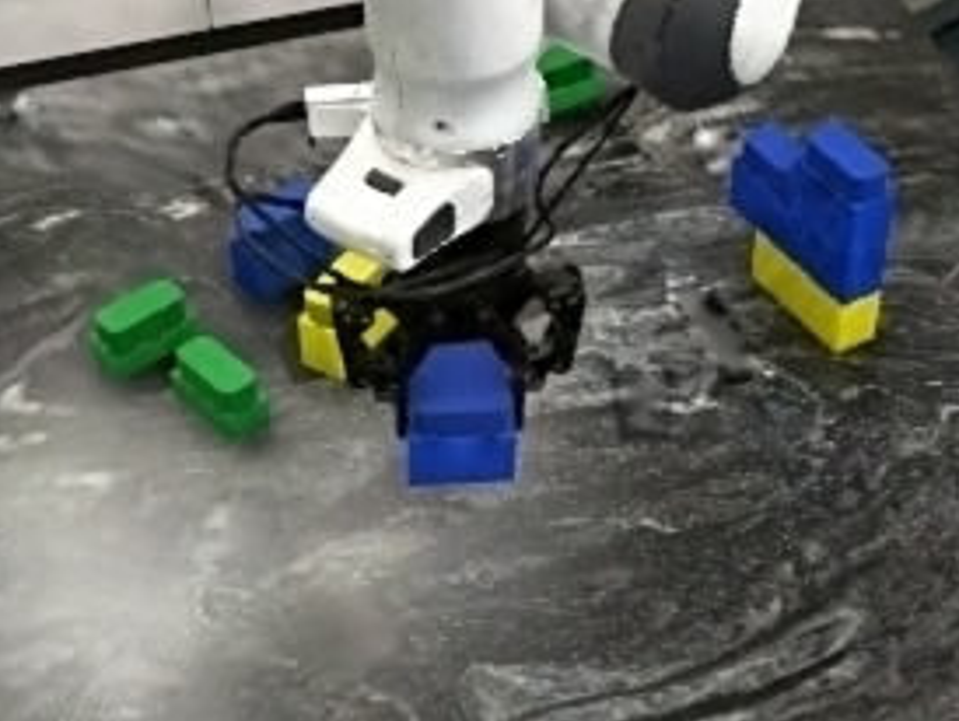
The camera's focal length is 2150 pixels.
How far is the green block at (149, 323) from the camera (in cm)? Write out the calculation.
Physical size ≈ 6.7 cm
Opposite edges: (94, 353), (185, 304)
Apparent size = √((185 − 94)² + (353 − 304)²) = 103 px
Distance from the camera = focal length × physical size / apparent size = 2150 × 6.7 / 103 = 139.9 cm
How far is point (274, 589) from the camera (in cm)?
125.7
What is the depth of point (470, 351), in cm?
125.5
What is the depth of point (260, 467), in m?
1.329
